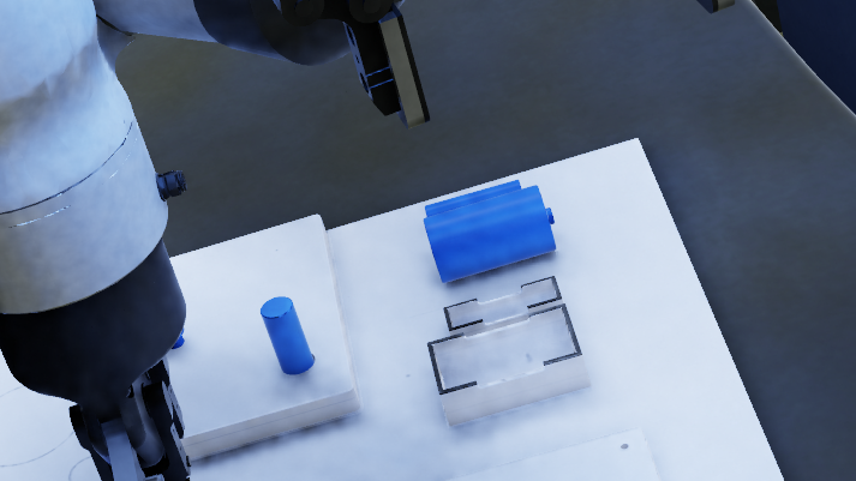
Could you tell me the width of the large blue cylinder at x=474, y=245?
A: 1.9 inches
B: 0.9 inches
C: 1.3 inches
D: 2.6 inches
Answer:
C
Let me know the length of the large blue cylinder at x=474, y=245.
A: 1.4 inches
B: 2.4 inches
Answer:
B
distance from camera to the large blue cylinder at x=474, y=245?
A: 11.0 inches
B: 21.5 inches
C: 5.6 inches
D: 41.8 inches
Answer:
D
